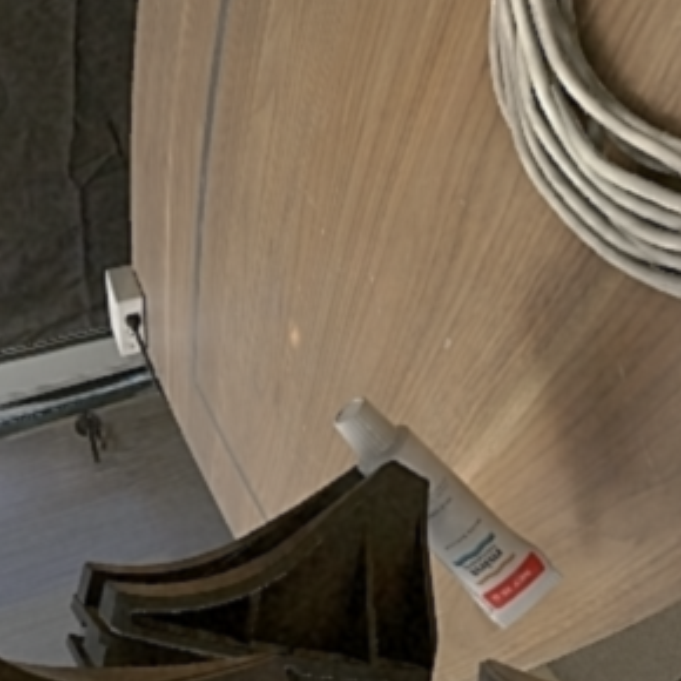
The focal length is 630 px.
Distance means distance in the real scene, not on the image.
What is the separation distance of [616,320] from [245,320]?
0.386 m

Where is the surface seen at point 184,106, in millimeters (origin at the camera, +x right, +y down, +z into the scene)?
(-152, -213, 554)

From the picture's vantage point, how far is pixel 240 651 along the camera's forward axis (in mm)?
152

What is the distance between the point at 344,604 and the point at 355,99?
0.240m

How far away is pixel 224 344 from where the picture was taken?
24.78 inches

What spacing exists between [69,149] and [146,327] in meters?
0.306

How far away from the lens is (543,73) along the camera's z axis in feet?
0.574

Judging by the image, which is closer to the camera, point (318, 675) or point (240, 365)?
point (318, 675)

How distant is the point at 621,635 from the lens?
1519 millimetres

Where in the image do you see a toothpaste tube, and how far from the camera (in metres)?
(508, 583), 0.240 metres

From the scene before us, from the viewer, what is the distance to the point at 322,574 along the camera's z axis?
18.9 cm

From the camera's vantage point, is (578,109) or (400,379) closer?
(578,109)

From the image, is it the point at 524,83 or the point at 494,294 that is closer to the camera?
the point at 524,83

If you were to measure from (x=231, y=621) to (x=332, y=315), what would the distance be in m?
0.254

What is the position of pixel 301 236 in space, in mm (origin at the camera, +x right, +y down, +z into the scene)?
(-26, -68, 408)

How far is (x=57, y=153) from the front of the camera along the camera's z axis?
836mm

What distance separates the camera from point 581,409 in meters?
0.240

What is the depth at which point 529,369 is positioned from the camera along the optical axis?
0.851 feet

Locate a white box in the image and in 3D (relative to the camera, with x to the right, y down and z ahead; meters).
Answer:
(127,320), at (-0.329, -0.023, 0.945)
